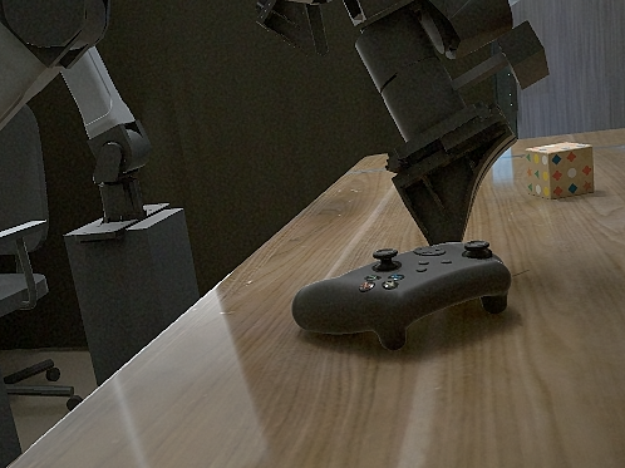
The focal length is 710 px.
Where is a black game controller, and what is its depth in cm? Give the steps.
Pixel: (409, 274)
Endpoints: (306, 329), (500, 259)
Apparent size = √((500 - 306)² + (329 - 259)²) = 206 px
Physical size ≈ 14.3 cm
Distance = focal length × physical size / apparent size = 710 × 14.3 / 206 = 49.3 cm
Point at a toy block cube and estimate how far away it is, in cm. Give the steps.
Pixel: (547, 175)
Endpoints: (526, 172), (593, 168)
Apparent size = √((593 - 526)² + (172 - 168)²) = 67 px
Physical size ≈ 7.6 cm
Distance = focal length × physical size / apparent size = 710 × 7.6 / 67 = 80.5 cm
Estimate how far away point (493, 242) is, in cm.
68.4
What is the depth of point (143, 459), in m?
0.372
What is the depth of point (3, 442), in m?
0.713
